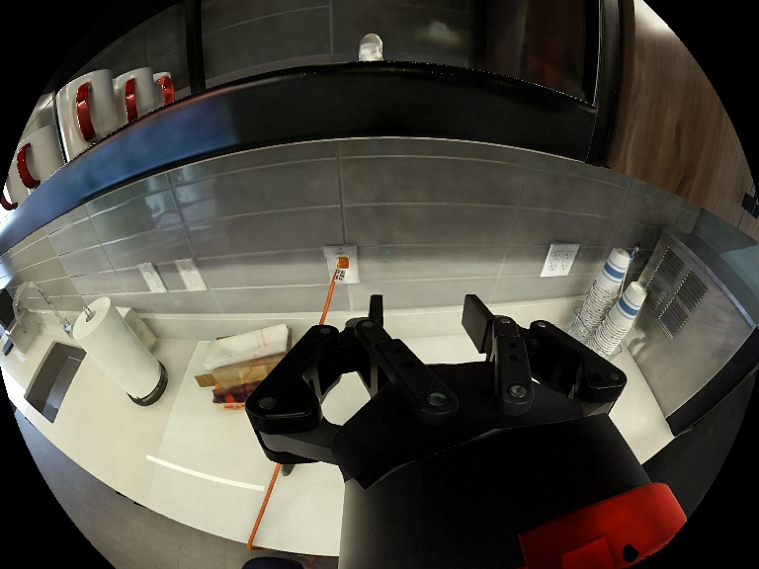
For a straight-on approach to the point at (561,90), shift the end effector 0.173 m to the right and 0.208 m up.
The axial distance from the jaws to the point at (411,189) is 0.400 m.
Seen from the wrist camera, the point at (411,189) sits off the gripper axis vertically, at 0.080 m up.
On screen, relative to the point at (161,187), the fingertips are lower.
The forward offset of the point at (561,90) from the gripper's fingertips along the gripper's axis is 0.094 m.
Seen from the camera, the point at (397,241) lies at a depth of 0.599 m.
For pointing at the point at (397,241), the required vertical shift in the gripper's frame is down.
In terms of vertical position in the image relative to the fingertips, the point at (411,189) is further up.
